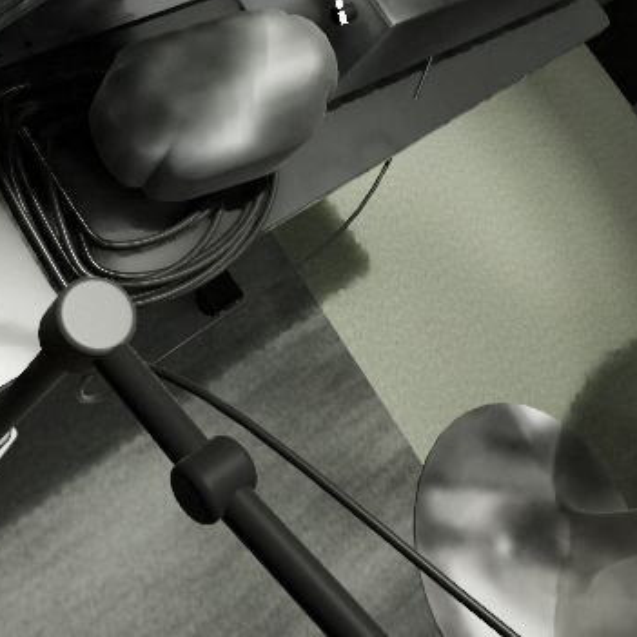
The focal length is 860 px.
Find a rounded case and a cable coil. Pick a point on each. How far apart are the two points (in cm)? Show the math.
Rounded case: at (224, 133), depth ≈ 54.8 cm
Cable coil: at (171, 276), depth ≈ 57.2 cm
Gap across the image ≈ 10.1 cm
Depth gap = 57.2 - 54.8 = 2.4 cm
Distance = sqrt(gap across the image^2 + depth gap^2) = sqrt(10.1^2 + 2.4^2) = 10.4 cm
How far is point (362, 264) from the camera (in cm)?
186.6
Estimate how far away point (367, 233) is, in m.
1.91
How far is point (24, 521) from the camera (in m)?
1.30
